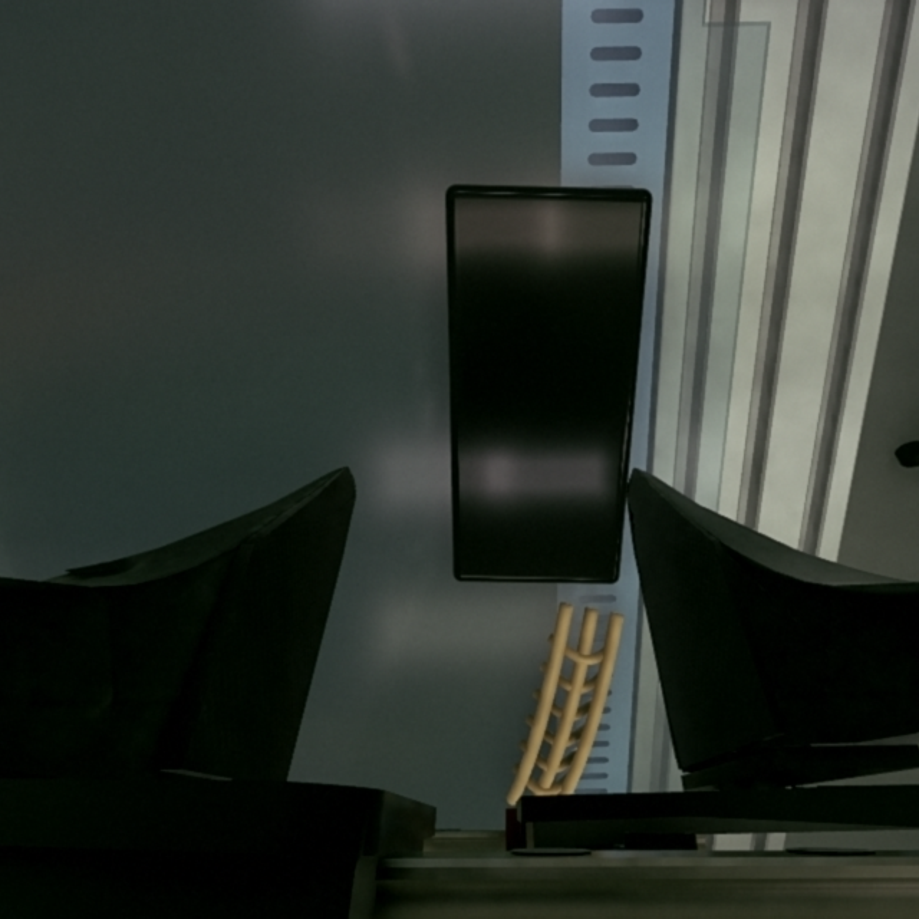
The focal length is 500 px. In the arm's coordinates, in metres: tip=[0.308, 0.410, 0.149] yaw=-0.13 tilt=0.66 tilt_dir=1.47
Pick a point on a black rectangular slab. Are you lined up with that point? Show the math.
Black rectangular slab: pixel (519, 412)
Spot straight below the gripper: (494, 425)
Offset right in the image ~ 0.009 m
Offset up in the image ~ 0.006 m
Image right, in the arm's axes = (cos(yaw), sin(yaw)) = (cos(-0.13), sin(-0.13)) = (0.992, -0.130)
Image up, in the arm's axes = (-sin(yaw), cos(yaw)) = (0.130, 0.992)
Move = offset right * image right + offset up * image up = 0.009 * (0.992, -0.130) + 0.006 * (0.130, 0.992) = (0.010, 0.005) m
New position = tip + move = (0.308, 0.410) + (0.010, 0.005) = (0.318, 0.415) m
Length of the move = sqrt(0.010**2 + 0.005**2) = 0.011 m
Lined up (within 0.02 m)? 0.011 < 0.02, so yes
